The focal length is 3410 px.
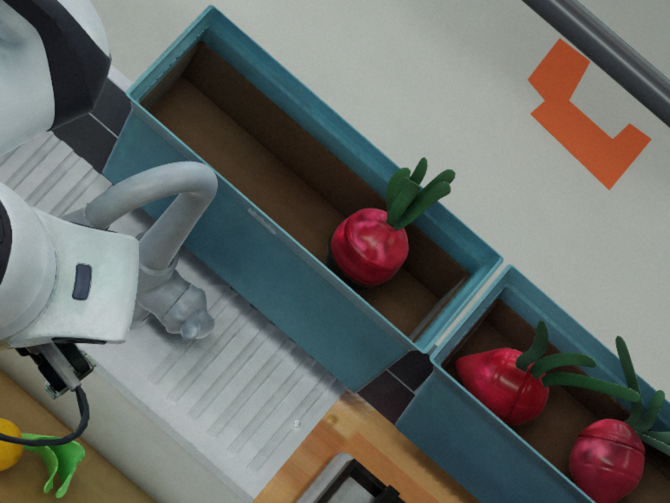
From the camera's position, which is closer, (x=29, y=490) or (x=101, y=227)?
(x=101, y=227)

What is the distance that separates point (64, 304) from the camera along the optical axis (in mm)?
1958

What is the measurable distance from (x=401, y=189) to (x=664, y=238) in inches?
42.52

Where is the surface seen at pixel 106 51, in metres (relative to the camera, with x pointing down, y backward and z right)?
(-0.111, -1.901, -0.127)

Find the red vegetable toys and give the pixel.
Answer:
[510,390]

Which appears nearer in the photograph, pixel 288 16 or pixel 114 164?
pixel 114 164

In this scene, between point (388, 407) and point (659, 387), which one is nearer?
point (388, 407)

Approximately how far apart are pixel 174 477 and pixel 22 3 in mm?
647

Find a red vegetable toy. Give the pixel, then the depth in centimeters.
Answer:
(380, 247), 226.0 centimeters

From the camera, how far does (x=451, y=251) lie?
2.305m

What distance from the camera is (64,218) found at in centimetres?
218.7

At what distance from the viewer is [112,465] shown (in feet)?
7.946

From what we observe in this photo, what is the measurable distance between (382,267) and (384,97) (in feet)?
3.214

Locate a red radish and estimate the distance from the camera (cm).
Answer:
(609, 458), 225.7 cm

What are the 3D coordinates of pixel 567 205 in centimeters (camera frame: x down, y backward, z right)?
(-4.4, -325.7, 22.1)

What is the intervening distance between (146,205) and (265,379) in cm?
15.1

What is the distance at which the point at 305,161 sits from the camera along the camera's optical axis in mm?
2322

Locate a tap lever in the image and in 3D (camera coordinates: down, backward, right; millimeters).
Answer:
(194, 323), at (48, -2274, -93)

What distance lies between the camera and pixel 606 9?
11.086 feet

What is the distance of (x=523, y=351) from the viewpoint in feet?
7.617

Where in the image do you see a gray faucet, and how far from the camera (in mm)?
(187, 180), 2171 mm

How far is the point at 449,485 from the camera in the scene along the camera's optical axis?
2.397 m
